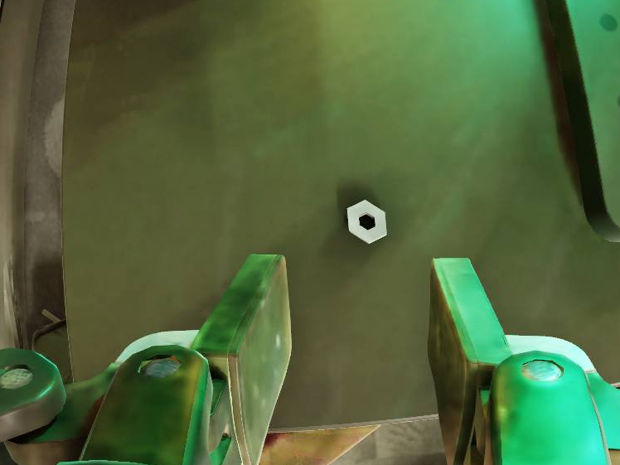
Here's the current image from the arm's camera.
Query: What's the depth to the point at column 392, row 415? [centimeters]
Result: Approx. 14.7 centimeters
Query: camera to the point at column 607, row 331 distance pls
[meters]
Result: Approx. 0.141 meters
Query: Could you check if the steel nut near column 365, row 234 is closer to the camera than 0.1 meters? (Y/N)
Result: N
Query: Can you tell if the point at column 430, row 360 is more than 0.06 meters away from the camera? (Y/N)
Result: Y
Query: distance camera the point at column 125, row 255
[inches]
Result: Approx. 6.3 inches
